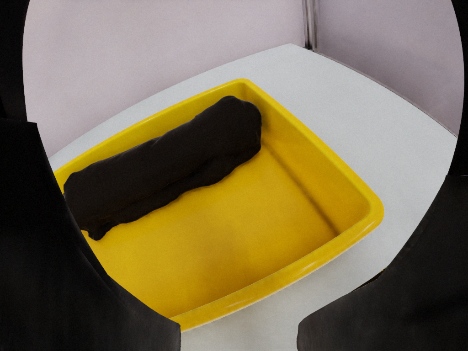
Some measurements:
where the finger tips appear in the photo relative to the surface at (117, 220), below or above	below
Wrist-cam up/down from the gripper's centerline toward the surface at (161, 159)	up
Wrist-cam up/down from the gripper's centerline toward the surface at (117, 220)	up
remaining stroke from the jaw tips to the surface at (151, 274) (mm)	135
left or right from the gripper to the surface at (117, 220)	left
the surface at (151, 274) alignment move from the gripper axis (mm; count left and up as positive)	(+86, -38)
